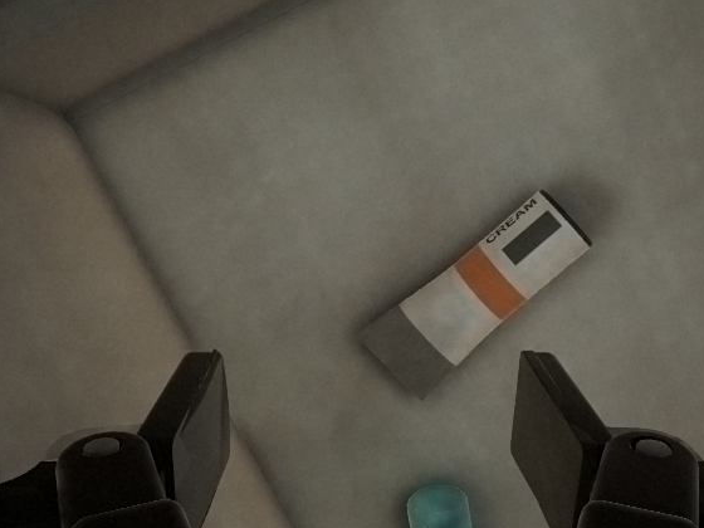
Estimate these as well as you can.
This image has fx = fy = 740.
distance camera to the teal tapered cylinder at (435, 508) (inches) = 12.5
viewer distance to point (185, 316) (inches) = 12.8
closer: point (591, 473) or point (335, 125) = point (591, 473)
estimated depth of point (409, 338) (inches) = 11.9
